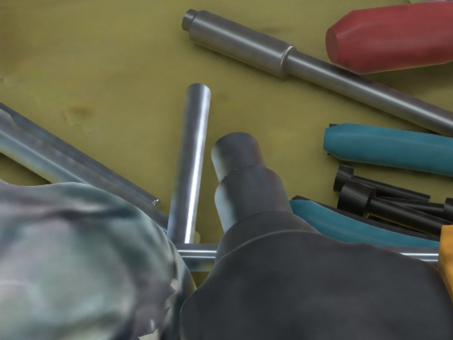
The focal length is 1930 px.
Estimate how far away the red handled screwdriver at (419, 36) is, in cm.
66.3
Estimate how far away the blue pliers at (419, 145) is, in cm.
60.9
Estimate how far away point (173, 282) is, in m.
0.558
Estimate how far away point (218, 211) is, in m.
0.569
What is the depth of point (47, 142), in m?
0.640
